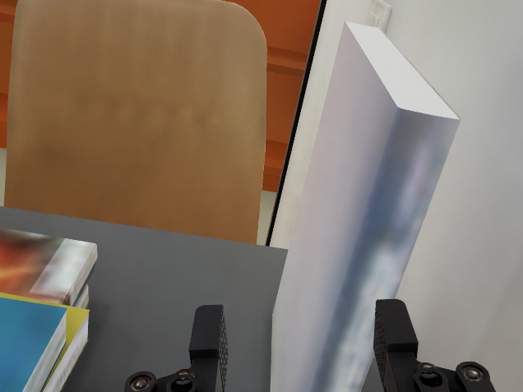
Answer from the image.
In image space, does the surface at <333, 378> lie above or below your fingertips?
In the camera image, the surface at <333, 378> is below the fingertips.

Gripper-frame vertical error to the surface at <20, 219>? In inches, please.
You'd move 5.2 inches down.

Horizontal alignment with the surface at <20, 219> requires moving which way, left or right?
From what I can see, left.

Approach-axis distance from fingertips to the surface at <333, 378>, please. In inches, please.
1.8 inches ahead.

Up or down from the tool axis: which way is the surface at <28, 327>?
Move the gripper down.

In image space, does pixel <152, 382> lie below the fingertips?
Yes.

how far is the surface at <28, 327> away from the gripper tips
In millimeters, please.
The gap is 135 millimeters.

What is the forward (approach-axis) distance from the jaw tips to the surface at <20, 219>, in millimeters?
Close to 293 millimeters.

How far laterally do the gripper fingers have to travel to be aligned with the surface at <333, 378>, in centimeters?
Around 1.8 centimeters to the right.

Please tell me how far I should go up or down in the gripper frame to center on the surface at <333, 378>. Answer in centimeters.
It's 6.3 centimeters down in the gripper's frame.

